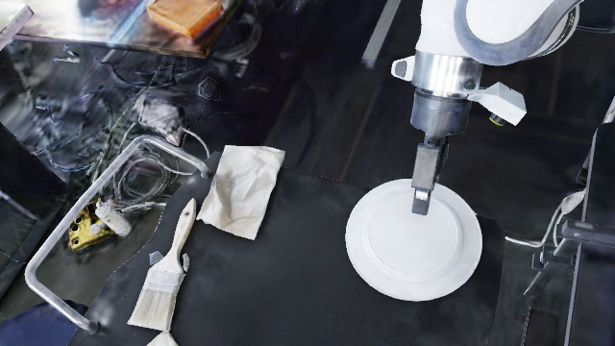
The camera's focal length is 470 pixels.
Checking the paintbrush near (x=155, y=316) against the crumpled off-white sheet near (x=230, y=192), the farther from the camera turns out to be the crumpled off-white sheet.
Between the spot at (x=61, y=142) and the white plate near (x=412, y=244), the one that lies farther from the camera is the spot at (x=61, y=142).
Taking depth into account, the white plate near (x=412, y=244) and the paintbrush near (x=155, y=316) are 37.5 centimeters apart.
